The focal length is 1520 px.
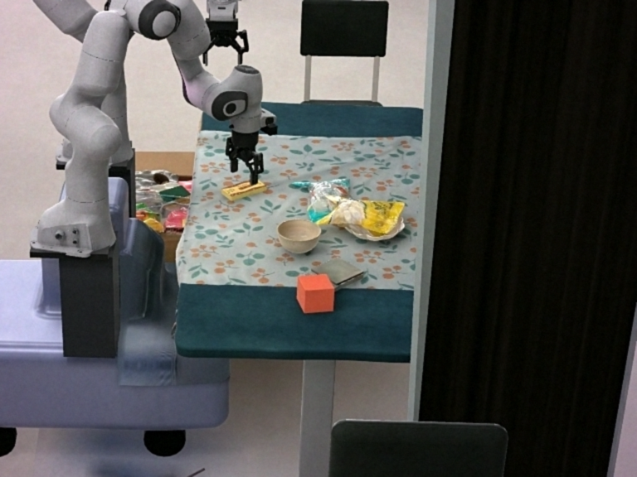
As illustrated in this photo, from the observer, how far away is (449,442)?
9.431ft

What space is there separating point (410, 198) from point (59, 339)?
1061 mm

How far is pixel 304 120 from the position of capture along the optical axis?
4.748m

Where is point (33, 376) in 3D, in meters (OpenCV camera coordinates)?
(-0.782, 0.379, 4.182)

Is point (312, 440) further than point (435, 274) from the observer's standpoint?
Yes

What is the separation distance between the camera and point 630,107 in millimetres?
3345

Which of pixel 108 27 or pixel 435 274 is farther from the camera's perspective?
pixel 108 27

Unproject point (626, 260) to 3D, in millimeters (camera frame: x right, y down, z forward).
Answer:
(718, 51, 3551)

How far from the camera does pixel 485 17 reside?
10.463 ft

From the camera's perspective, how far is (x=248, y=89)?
4.101m

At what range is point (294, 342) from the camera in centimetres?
366.6

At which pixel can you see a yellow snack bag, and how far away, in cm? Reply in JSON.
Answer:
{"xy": [383, 214], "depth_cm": 414.3}

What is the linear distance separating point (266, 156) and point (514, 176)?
127.5cm

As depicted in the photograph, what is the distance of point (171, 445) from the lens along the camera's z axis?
14.294 feet

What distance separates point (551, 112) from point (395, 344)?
716 millimetres

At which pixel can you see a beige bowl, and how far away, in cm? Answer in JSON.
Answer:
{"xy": [293, 233], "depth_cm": 408.1}

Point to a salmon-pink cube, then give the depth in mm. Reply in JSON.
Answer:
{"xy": [309, 292], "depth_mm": 3750}

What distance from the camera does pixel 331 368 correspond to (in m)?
3.839

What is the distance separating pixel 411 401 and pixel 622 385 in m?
0.529

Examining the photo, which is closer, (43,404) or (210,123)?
(43,404)
